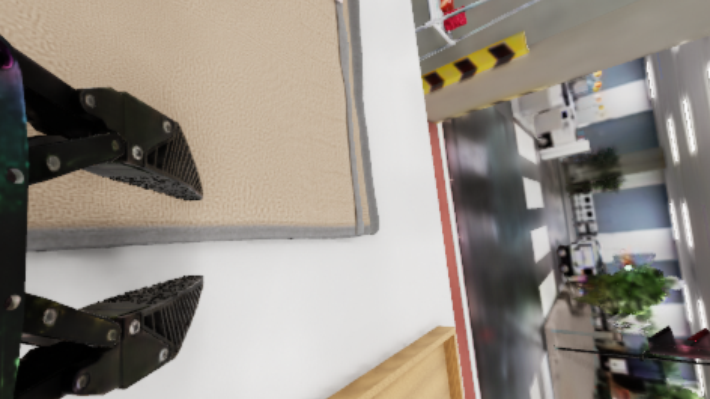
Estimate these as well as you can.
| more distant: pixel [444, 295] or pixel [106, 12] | pixel [444, 295] |
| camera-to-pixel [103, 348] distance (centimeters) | 10 |
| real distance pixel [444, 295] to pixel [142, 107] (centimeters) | 50 |
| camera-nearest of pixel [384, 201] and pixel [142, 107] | pixel [142, 107] |
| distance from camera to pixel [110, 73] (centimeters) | 19 |
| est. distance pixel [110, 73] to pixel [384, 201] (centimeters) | 31 |
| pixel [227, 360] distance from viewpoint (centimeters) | 22 |
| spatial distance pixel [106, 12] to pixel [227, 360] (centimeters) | 23 |
